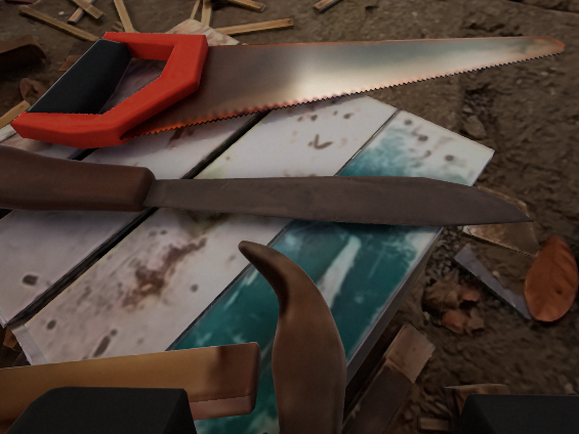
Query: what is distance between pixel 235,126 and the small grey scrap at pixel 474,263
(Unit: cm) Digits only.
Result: 47.6
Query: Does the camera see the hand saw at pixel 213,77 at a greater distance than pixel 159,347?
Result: Yes
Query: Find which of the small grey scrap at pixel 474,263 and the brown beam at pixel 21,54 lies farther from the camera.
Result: brown beam
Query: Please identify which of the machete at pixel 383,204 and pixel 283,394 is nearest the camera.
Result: pixel 283,394
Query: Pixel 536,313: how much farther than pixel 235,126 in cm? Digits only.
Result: 24.7
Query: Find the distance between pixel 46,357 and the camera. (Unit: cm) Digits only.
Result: 20.8
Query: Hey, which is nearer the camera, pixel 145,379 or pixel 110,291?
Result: pixel 145,379
